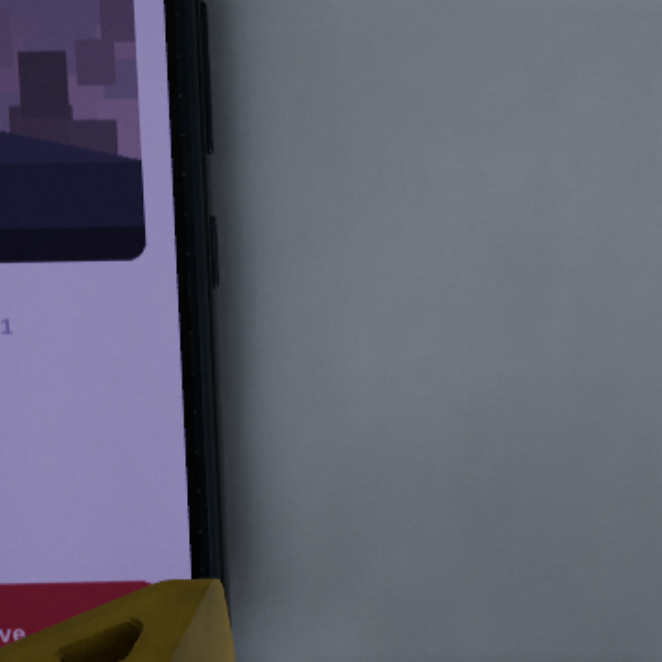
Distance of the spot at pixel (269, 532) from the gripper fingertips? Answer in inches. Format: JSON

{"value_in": 2.5}

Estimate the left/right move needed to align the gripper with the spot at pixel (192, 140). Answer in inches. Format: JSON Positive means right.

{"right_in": -1.5}

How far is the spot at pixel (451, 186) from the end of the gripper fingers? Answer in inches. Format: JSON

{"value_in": 2.7}

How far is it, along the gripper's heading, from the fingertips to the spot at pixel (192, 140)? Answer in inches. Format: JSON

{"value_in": 2.4}

